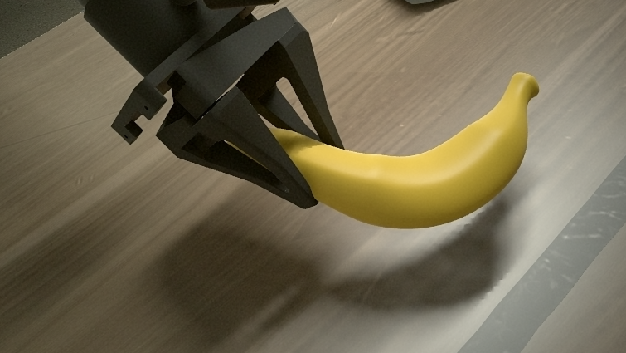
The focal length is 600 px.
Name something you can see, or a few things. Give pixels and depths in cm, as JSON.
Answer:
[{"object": "yellow toy banana", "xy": [456, 164], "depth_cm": 29.8}]

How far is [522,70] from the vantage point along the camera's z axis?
0.43 metres

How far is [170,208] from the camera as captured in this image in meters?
0.40

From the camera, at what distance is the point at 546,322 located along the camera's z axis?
305 mm

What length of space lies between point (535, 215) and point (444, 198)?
8.5 cm

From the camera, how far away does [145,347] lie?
0.33m

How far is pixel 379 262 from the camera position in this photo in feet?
1.12

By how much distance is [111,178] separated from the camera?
0.42 m

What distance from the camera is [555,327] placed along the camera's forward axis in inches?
11.90

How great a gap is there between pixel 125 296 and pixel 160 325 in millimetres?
32

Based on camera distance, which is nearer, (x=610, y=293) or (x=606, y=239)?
(x=610, y=293)

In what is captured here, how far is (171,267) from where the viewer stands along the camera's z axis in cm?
36.4

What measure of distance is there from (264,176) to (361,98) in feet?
0.47

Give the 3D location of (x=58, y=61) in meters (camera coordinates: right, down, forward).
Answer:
(-0.222, -0.101, 0.526)

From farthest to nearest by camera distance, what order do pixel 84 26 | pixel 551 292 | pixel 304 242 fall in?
pixel 84 26 > pixel 304 242 > pixel 551 292

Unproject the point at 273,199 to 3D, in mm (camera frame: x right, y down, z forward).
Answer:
(-25, 15, 386)

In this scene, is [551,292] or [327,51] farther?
[327,51]

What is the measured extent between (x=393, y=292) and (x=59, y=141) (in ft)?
0.93
